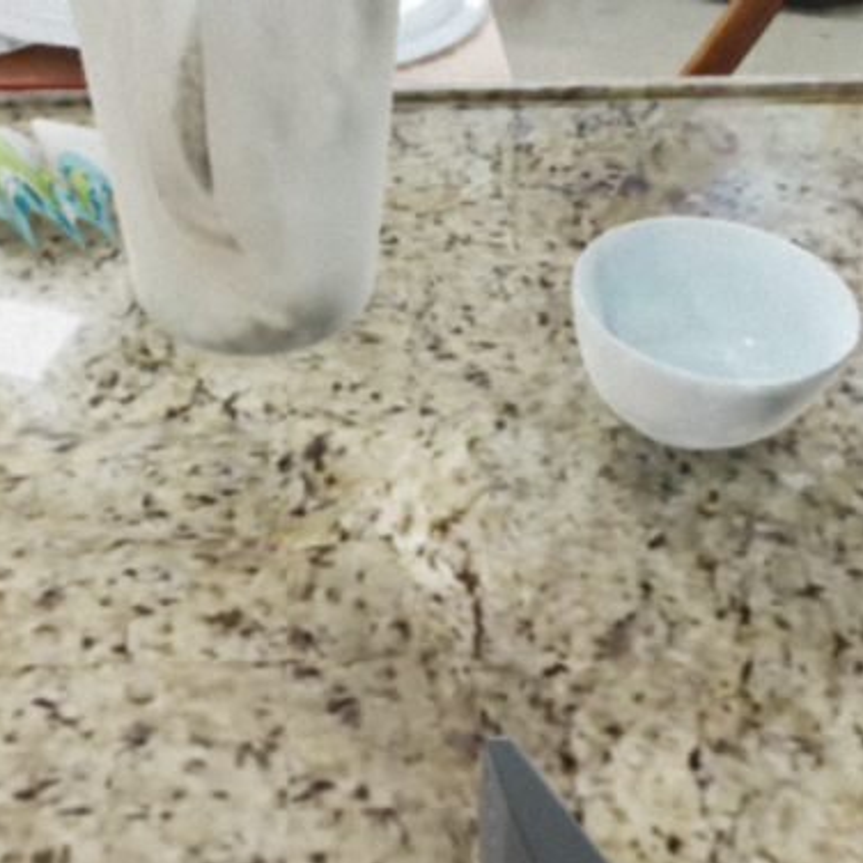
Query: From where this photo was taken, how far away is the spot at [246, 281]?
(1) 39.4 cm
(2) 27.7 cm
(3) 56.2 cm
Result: 3
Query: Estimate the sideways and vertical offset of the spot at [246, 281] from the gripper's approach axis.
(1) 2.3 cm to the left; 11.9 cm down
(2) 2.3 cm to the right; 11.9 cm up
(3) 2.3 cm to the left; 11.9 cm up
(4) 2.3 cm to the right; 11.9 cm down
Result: 1
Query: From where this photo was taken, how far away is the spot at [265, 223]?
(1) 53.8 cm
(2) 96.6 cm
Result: 1
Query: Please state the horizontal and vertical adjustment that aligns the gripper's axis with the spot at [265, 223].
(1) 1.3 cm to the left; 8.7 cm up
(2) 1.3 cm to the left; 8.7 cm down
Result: 2
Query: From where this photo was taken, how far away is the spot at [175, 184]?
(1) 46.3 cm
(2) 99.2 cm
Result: 1
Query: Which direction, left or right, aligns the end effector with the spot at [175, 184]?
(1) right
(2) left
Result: 2
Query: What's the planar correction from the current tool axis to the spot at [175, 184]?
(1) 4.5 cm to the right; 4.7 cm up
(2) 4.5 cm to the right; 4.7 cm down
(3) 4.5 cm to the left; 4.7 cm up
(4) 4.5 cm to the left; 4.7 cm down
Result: 4
